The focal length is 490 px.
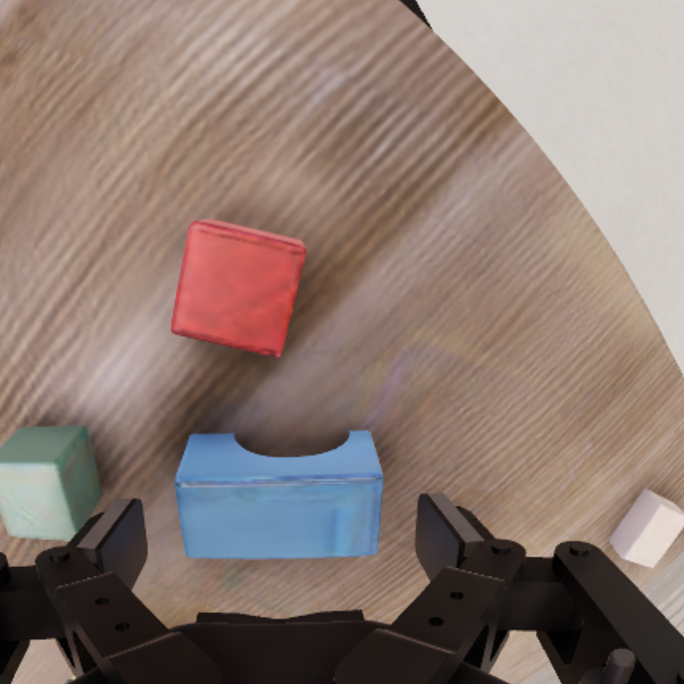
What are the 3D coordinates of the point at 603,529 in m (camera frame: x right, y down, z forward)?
(0.124, 0.084, 0.192)

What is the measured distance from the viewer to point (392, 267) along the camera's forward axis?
0.491 feet

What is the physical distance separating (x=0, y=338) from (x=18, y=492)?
2.14 inches

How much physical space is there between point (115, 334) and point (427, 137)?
117mm

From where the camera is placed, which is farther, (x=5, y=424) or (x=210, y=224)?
(x=5, y=424)

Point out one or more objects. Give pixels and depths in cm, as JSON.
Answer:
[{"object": "cream block", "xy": [641, 521], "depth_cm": 18.0}, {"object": "green cube", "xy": [26, 467], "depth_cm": 12.2}, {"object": "red cube", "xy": [230, 284], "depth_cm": 11.5}]

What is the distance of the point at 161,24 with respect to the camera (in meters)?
0.120

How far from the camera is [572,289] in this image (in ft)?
0.520

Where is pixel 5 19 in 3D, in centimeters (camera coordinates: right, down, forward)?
(-10.8, -11.2, 11.0)

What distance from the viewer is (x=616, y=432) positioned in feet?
0.582

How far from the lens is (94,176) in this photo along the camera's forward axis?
0.429 feet

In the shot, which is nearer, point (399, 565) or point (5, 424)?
point (5, 424)

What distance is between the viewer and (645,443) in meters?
0.182

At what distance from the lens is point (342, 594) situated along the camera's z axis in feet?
0.602

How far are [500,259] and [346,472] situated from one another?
0.274 feet

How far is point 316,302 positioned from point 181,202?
0.169ft

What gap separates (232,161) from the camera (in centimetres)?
13.5

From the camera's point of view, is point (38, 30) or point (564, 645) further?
point (38, 30)
